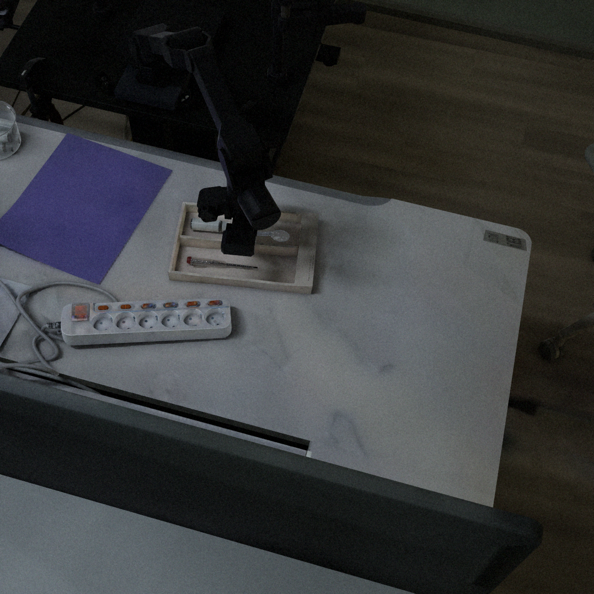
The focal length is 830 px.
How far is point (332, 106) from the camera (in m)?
2.912
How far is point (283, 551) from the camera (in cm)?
134.6
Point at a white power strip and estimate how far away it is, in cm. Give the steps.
Pixel: (195, 313)
Edges: (46, 325), (231, 317)
Span in pixels = sqrt((231 - 46)**2 + (325 - 317)**2) = 185 px
Real span ~ 34.1 cm
Depth = focal length * real span / span in pixels = 830 * 34.1 / 185 = 153.0 cm
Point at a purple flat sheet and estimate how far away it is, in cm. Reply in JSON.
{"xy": [88, 216], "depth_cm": 171.7}
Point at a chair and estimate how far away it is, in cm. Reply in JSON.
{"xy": [550, 345], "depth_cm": 236.6}
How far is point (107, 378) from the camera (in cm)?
152.4
